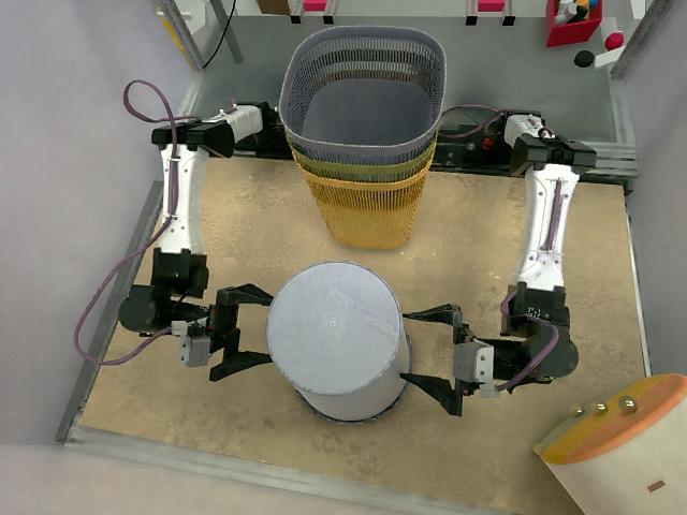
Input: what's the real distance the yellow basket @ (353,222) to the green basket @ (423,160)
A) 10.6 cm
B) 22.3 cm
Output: B
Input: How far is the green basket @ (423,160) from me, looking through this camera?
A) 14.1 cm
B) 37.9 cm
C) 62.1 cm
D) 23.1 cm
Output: C
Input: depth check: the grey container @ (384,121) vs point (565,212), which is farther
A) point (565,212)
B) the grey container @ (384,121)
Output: B
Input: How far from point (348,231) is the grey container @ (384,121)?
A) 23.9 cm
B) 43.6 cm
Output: A
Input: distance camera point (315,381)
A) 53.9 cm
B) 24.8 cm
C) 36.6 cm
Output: A
